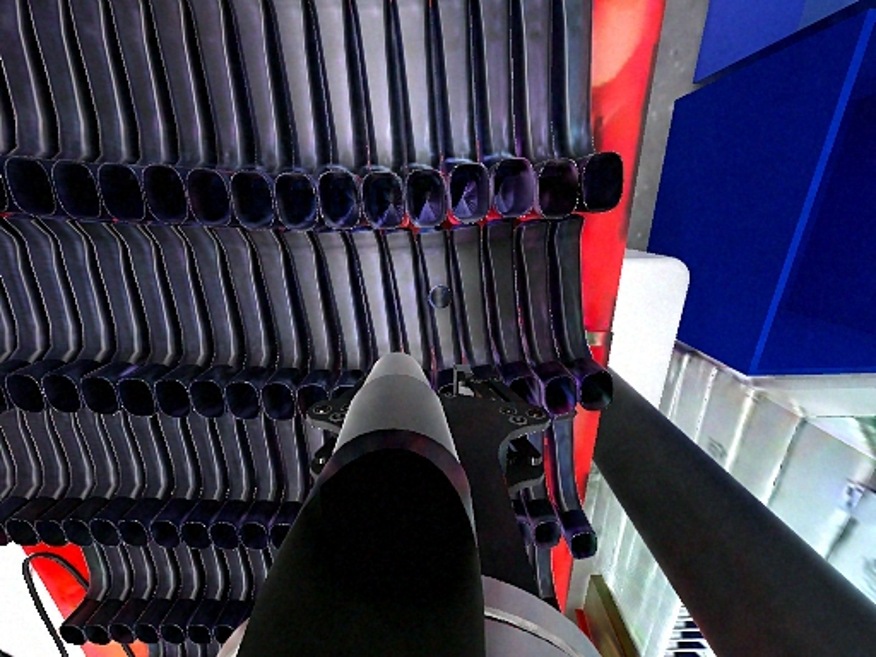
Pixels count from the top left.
Prompt: Please state the horizontal and vertical adjustment that aligns the gripper's axis with pixel (171, 615).
a) right 26.8 cm, up 28.7 cm
b) left 26.8 cm, up 28.7 cm
c) right 26.8 cm, down 28.7 cm
d) left 26.8 cm, down 28.7 cm
Response: d

Prompt: How far should the end effector advance along its axis to be level with pixel (48, 358)?
a) 3.9 cm
b) 5.7 cm
Response: b

Prompt: Is the fingertip distance to pixel (82, 467) shorter than 30 cm?
a) Yes
b) No
Response: b

Prompt: Relative to the gripper, how far over to the left or right is pixel (48, 358)?
a) right 29.7 cm
b) left 29.7 cm
Response: b

Prompt: How far must you still advance to be level with pixel (171, 615)?
a) 3.9 cm
b) 8.1 cm
Response: b

